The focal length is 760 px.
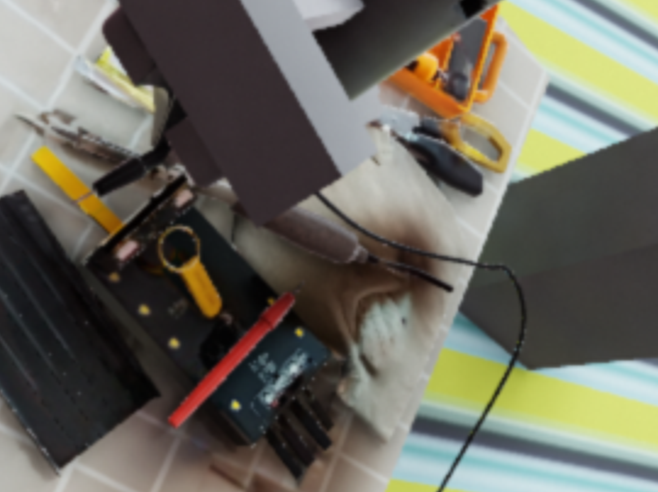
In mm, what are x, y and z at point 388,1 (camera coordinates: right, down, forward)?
(15, -66, 224)

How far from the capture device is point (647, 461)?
914 mm

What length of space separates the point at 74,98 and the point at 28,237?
8.0cm

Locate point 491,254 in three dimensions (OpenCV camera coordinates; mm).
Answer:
(156, 13, 769)

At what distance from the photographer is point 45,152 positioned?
381 mm

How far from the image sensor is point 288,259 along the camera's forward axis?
0.444m

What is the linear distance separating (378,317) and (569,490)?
500mm

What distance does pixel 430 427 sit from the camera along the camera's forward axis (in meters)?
0.750

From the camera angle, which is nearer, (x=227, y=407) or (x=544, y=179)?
(x=227, y=407)

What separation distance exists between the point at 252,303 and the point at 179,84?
24.5 cm

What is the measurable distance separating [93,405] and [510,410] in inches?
21.82

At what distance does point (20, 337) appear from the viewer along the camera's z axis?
0.353m

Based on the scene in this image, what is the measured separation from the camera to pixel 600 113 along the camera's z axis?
0.993 meters

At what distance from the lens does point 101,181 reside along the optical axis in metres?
0.324

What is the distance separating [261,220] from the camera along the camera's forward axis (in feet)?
0.577
